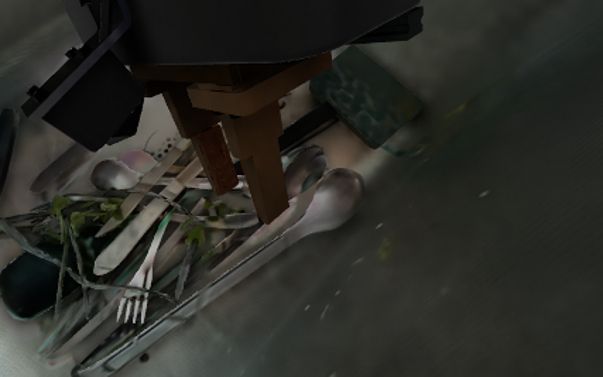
**Depth order question: does point (x=482, y=171) come after the spoon at pixel (x=126, y=178) going away from the camera? Reply YES or NO.**
NO

**Tell me how far into the scene point (x=585, y=65) sits, measured from the camera. Report lengths in centimetres. Tell me briefly.**
16.1 cm or so.

**Report the point-to-point distance between the dark green sponge at pixel (x=349, y=91) and the spoon at pixel (x=126, y=178). Report lengths in centimetres. Tell me briefly.**
25.0 cm

**What's the distance from my viewpoint to the dark green sponge at pixel (x=349, y=91) in centimetres? Tell me briefly.**
Estimated at 31.9 cm.

